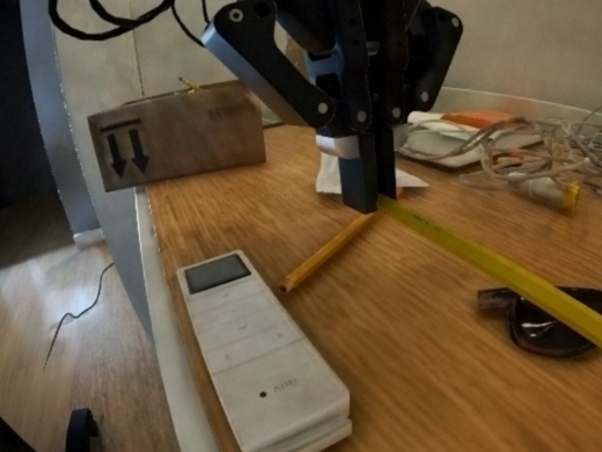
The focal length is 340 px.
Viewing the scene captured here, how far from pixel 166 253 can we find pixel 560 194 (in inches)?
13.01

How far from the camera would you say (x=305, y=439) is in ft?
0.33

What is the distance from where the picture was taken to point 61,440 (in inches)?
29.18

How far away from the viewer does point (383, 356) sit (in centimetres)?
14.4

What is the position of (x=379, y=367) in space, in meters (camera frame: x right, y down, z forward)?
(0.034, 0.062, 0.138)

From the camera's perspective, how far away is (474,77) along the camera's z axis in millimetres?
581

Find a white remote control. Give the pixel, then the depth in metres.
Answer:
(222, 301), 0.166 metres

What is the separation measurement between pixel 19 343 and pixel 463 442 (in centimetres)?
176.6

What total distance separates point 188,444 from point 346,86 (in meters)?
0.16

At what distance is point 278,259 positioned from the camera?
22.9 centimetres

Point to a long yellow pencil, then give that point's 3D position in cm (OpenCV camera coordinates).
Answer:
[547,292], at (7.3, 2.0, 8.2)

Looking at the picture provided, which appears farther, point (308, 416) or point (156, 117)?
point (156, 117)

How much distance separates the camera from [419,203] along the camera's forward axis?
0.28 meters

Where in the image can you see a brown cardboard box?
[221, 130]

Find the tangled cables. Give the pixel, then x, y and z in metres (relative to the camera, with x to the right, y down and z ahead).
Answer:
(515, 118), at (0.167, -0.083, 0.221)

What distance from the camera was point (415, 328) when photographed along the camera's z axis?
6.15 inches

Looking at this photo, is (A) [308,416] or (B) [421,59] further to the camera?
(B) [421,59]

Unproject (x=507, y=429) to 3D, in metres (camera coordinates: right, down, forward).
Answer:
(0.078, 0.077, 0.097)

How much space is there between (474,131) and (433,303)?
0.32 m

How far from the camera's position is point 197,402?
139mm

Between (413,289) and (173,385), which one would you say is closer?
(173,385)
